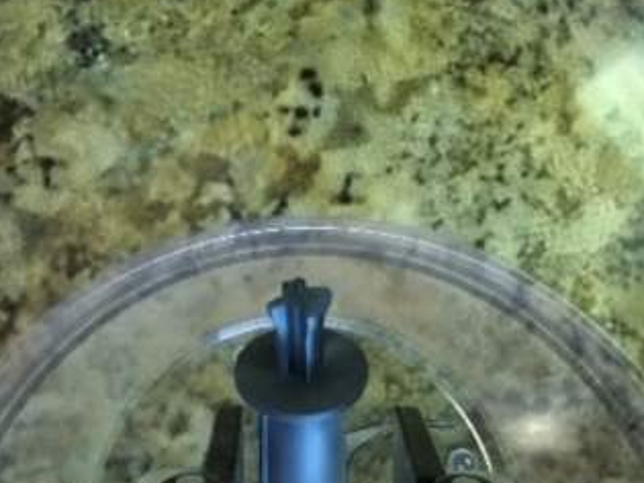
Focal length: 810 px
Check whether the distance from the camera to the food processor blade at column 309, row 479 exceeds 8.6 cm.
Yes
Find the distance between pixel column 612, row 68 and the camera. Give it in centimeters. Digits only.
25.3
Let me know the depth of pixel column 528, row 172. Give it in centimeters. Digits only.
24.6
What is the distance between the camera and pixel column 452, row 13? Give it in centimeters. Digits only.
25.4
Can you tell how far pixel column 103, row 203 is from the camera? Give it in centimeters. Digits only.
23.9
